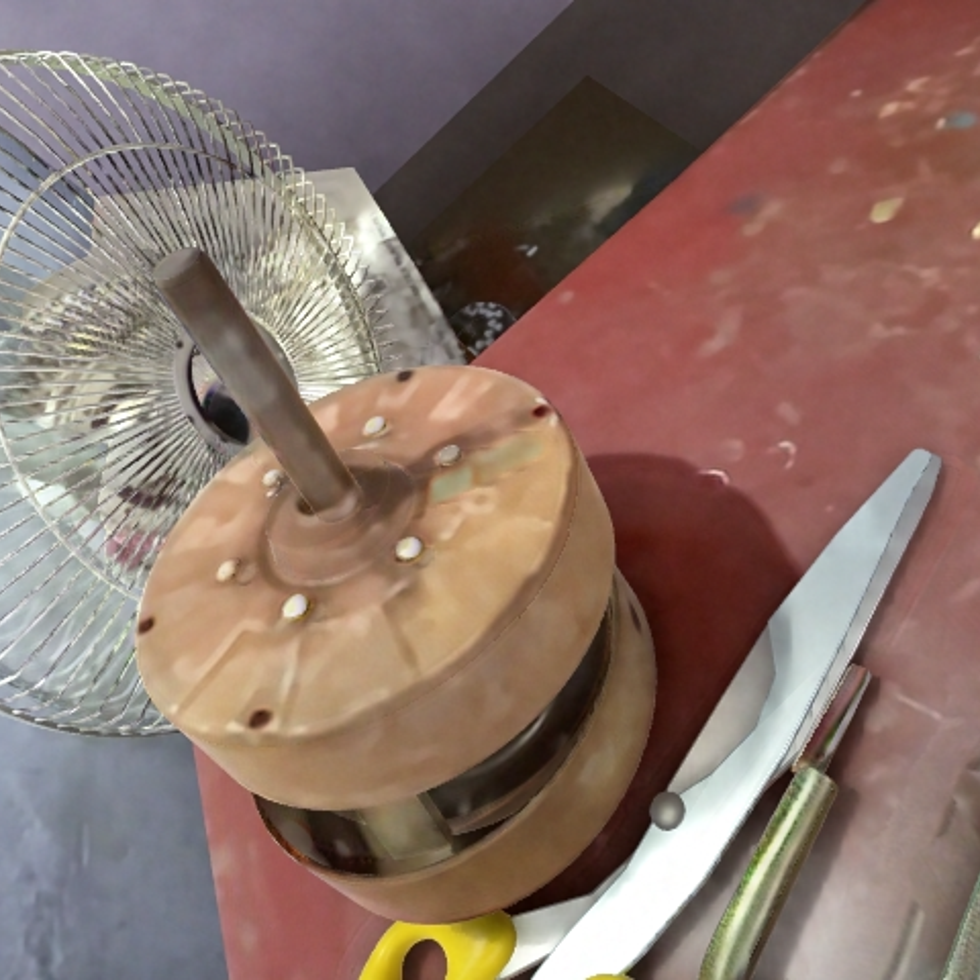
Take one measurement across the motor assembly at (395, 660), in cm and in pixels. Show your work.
Actual size: about 15.7 cm
Edges: (384, 916), (409, 367)
Apparent size = sqrt((409 - 384)^2 + (916 - 367)^2) = 550 px
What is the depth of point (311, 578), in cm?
22.0
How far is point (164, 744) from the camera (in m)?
0.915
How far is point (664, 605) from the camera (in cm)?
28.5
